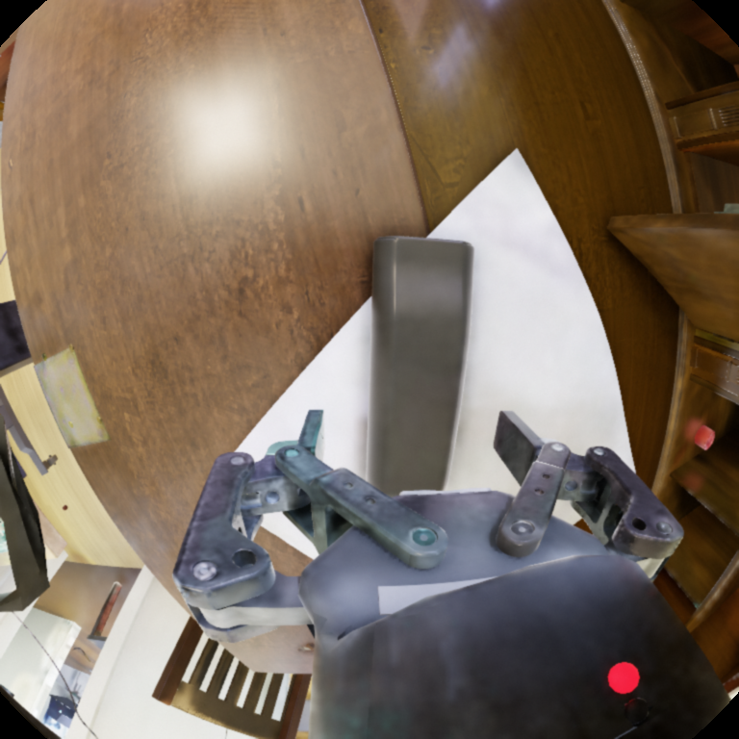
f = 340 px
gripper lateral delta to the point at x=125, y=432 (inches; count left as positive): 8.2
the point at x=337, y=403 side relative to gripper (left/right): left
forward TCP travel left to the dark elongated block @ x=407, y=443 (inches): 0.3
